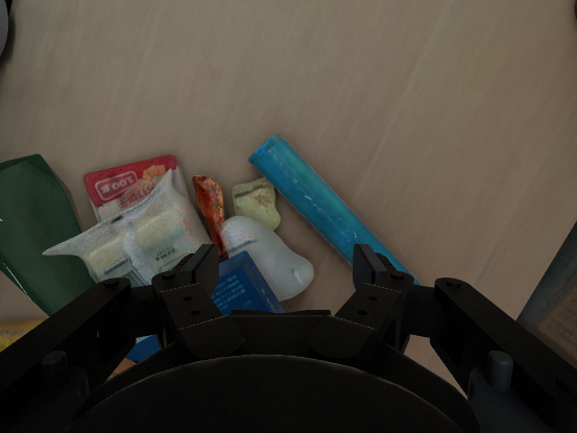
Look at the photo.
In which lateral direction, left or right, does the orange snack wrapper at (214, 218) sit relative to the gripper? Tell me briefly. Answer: I'd say left.
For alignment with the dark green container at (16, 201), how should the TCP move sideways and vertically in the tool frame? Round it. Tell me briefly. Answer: Jog 0.26 m left and 0.00 m up.
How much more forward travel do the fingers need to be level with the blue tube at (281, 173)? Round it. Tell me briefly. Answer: Approximately 0.18 m.
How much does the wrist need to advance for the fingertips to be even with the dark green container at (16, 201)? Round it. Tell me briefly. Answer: Roughly 0.15 m ahead of the tips.
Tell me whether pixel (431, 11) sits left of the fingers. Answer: No.
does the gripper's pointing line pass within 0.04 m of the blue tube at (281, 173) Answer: Yes.
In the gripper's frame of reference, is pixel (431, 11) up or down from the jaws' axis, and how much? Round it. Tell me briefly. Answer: Go 0.20 m up.
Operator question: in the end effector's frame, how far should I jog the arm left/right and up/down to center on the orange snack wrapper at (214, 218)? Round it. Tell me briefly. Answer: The gripper should go 0.08 m left and 0.03 m down.
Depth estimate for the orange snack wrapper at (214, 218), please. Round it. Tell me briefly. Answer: That's 0.36 m.
